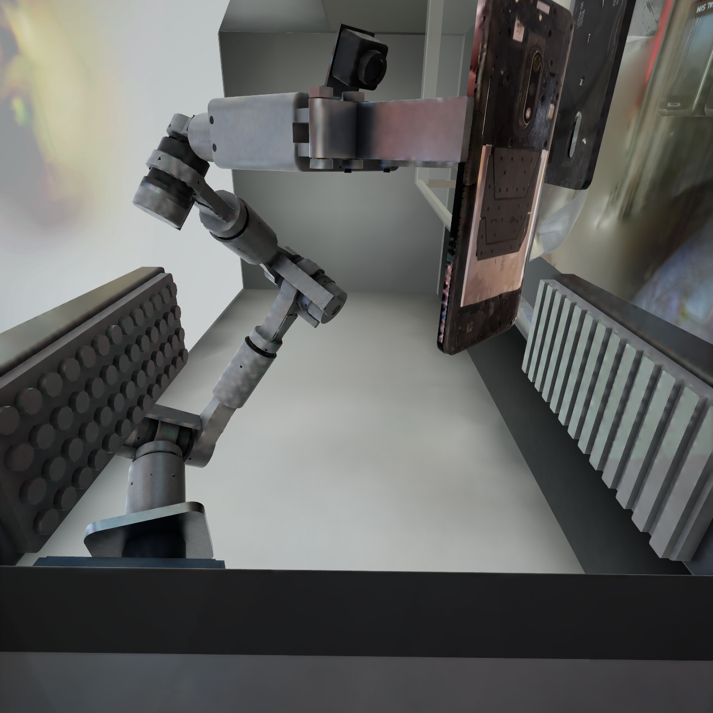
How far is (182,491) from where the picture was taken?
651mm

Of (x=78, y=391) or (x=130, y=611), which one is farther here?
(x=78, y=391)

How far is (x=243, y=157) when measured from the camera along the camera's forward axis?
279 millimetres

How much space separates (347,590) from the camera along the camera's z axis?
1.03 inches

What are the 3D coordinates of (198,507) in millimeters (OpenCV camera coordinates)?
(-211, 201, 575)

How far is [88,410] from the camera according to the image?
0.064 m

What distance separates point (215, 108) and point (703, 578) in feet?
1.095

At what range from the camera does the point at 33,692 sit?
0.83 inches

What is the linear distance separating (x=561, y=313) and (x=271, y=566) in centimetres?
184.4

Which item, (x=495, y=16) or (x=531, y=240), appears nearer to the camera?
(x=495, y=16)

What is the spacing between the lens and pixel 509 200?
0.690 ft

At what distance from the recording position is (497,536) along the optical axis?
1.839m

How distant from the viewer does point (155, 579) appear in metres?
0.027

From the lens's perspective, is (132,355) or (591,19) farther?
(591,19)

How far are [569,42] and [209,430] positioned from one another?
0.704 meters

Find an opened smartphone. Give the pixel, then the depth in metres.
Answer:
[501,49], 0.169 metres

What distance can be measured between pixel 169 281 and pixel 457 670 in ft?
0.290

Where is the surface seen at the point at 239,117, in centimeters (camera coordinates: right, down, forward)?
(-7.4, -15.0, 27.0)
